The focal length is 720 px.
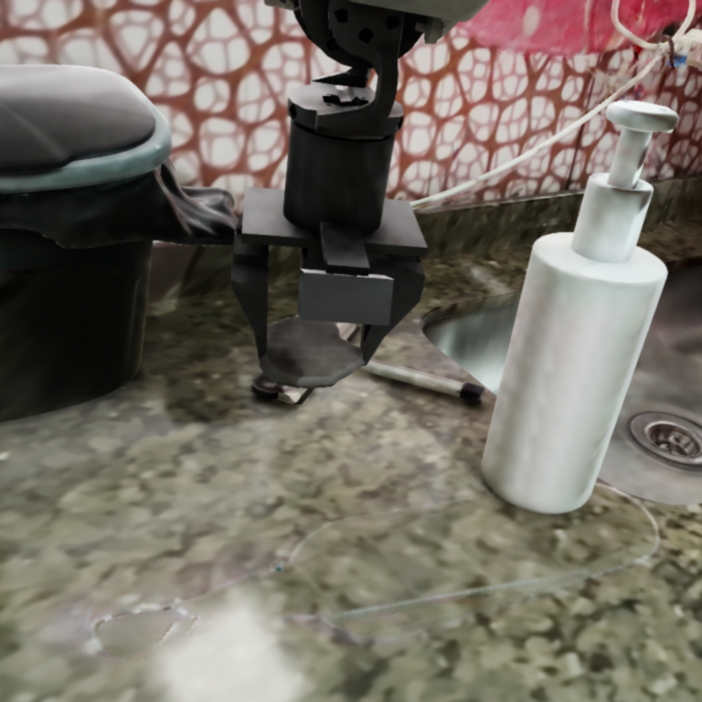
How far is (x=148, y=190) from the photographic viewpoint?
447mm

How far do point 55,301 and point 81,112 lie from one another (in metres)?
0.12

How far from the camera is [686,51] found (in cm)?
79.5

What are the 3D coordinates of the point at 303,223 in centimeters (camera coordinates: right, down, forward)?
(-2.6, -7.0, 39.8)

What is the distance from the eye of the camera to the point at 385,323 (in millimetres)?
342

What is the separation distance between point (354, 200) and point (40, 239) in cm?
18.6

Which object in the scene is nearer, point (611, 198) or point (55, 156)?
point (611, 198)

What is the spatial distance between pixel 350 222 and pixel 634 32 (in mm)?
601

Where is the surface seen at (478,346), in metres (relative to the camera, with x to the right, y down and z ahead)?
(0.133, -0.004, 0.758)

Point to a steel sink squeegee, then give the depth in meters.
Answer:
(394, 370), 0.571 meters

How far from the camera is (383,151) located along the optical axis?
38.0cm

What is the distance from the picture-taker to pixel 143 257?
48.8cm

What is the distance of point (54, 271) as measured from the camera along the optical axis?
439mm

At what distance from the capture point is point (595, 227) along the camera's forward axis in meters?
0.38

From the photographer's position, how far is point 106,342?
19.54 inches

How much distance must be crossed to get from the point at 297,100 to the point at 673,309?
0.69 m

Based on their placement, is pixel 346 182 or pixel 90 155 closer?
pixel 346 182

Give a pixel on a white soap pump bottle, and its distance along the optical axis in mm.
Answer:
(577, 332), 392 mm

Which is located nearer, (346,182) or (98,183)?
(346,182)
